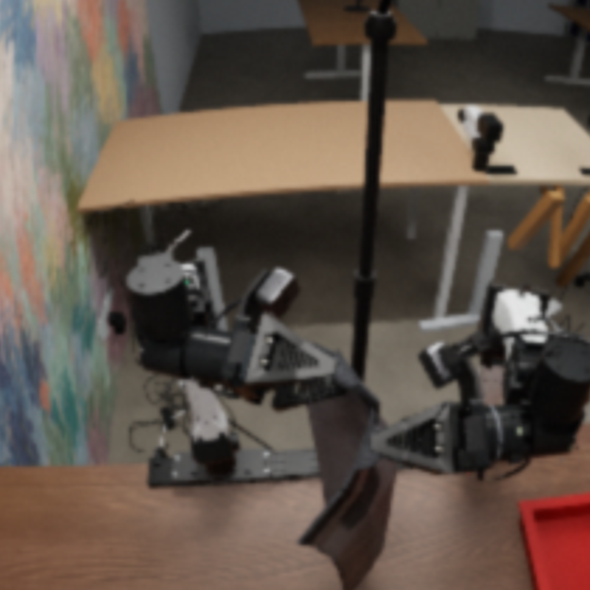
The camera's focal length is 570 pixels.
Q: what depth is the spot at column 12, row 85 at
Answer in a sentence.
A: The spot at column 12, row 85 has a depth from the camera of 1.40 m.
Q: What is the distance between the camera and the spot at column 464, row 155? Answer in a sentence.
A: Judging by eye, the spot at column 464, row 155 is 2.11 m from the camera.
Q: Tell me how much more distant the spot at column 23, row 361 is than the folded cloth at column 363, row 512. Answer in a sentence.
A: The difference in camera distance, the spot at column 23, row 361 minus the folded cloth at column 363, row 512, is 0.80 m.
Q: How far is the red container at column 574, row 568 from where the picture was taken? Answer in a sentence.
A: The estimated depth of the red container at column 574, row 568 from the camera is 0.91 m.
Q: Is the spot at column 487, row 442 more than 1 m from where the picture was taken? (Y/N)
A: N
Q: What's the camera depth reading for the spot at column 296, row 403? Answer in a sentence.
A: From the lens, the spot at column 296, row 403 is about 0.58 m away.
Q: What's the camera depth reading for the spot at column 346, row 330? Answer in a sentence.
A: The camera sees the spot at column 346, row 330 at a depth of 2.49 m.
